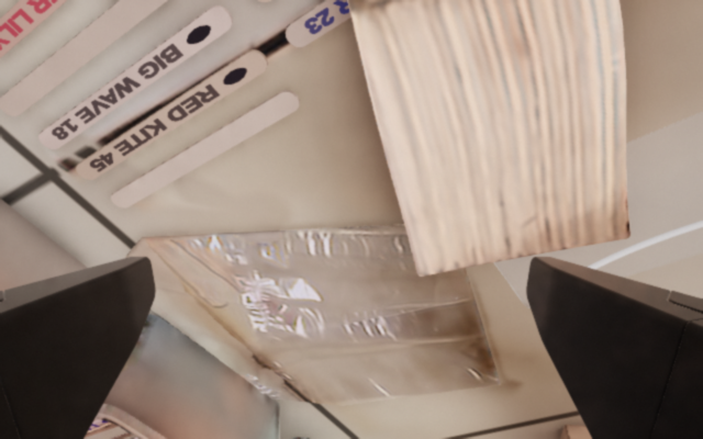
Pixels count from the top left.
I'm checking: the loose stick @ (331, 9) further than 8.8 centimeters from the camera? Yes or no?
Yes
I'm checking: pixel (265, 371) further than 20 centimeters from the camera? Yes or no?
Yes
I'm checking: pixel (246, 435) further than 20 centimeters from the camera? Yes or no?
Yes
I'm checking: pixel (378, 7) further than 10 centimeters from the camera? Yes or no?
Yes
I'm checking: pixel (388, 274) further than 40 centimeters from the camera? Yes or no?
No
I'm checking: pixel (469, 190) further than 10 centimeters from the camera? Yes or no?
Yes
